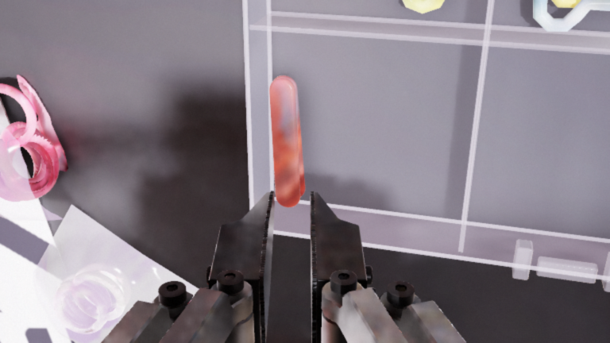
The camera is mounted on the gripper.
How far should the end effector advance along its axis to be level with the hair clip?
1.1 cm.

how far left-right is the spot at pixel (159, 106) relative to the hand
4.8 cm left.

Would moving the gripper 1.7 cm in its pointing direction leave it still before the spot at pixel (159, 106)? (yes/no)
Yes.

